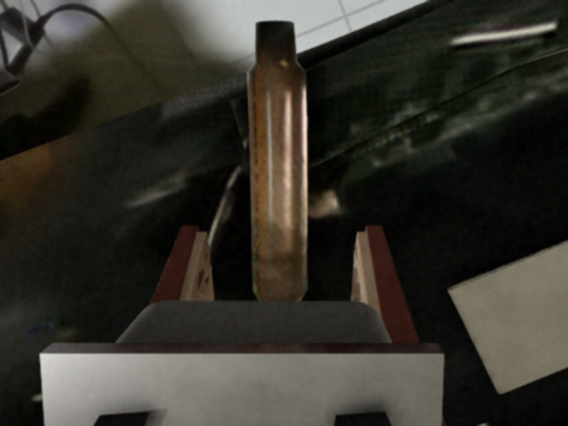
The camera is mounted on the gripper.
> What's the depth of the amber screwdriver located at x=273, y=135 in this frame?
13.7 cm
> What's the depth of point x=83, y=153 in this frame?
18.3 cm
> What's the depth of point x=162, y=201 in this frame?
16.3 cm
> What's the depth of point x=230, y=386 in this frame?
4.0 cm
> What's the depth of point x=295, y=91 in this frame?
13.6 cm
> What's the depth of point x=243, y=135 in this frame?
15.0 cm
